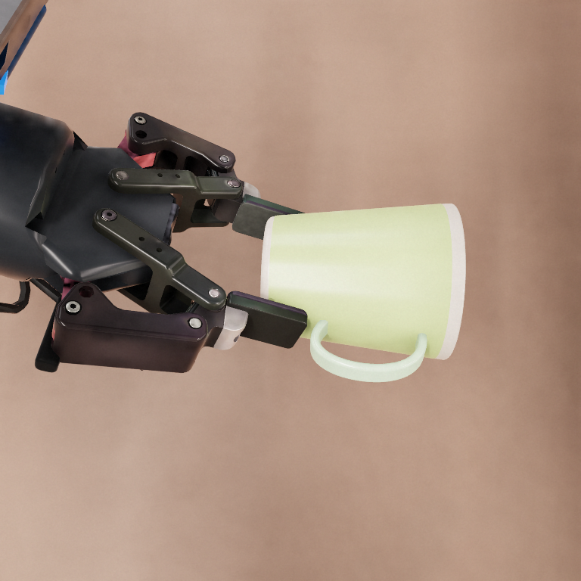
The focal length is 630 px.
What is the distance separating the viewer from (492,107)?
0.62 meters

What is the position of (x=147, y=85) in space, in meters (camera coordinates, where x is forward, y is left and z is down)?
(0.628, 0.144, -0.205)

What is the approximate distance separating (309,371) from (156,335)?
0.33 metres

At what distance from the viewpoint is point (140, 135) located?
1.043 feet

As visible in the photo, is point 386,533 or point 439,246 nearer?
point 439,246

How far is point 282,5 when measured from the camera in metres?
0.65

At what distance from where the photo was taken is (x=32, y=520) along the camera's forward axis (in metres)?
0.54

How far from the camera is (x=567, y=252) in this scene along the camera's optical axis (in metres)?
0.58

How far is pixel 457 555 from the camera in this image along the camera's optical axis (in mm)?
527

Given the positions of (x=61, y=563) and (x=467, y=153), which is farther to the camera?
(x=467, y=153)

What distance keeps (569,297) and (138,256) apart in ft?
1.46

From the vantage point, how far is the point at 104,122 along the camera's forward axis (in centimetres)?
62.0

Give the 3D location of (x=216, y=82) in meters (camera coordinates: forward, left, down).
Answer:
(0.628, 0.074, -0.209)

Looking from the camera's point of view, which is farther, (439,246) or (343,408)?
(343,408)

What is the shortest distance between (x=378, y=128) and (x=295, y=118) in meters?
0.08

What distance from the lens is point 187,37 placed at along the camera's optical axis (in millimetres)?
640

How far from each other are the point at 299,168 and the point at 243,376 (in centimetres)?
20.7

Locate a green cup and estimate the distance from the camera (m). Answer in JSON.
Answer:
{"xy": [421, 261], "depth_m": 0.273}
